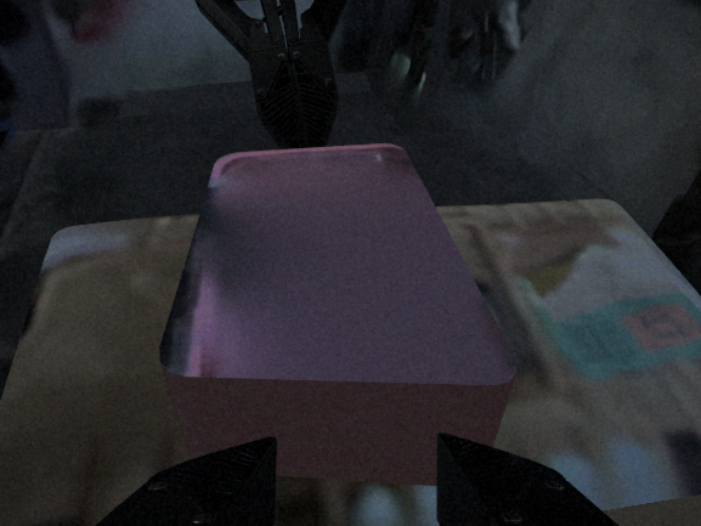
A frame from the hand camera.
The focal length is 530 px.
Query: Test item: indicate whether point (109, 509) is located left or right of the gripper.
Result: left
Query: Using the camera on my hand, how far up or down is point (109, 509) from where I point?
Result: 0.8 inches down
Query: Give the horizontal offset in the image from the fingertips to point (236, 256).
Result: 2.0 inches left
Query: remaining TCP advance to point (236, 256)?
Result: 1.5 inches
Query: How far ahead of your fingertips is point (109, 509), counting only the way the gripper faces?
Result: 1.0 inches
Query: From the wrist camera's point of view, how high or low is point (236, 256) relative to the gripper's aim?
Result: 3.0 inches up
